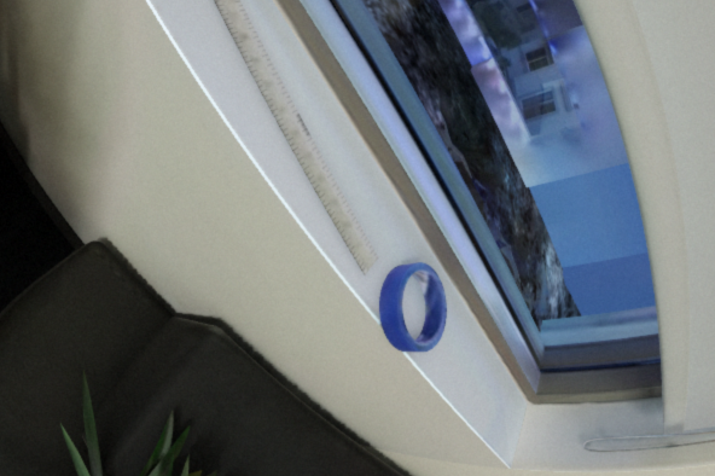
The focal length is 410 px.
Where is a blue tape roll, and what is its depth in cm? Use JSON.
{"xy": [395, 299], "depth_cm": 39.6}
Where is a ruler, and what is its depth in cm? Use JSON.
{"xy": [308, 158], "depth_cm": 37.1}
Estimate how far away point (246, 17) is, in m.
0.342
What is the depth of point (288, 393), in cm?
60.7
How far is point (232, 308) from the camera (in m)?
0.543
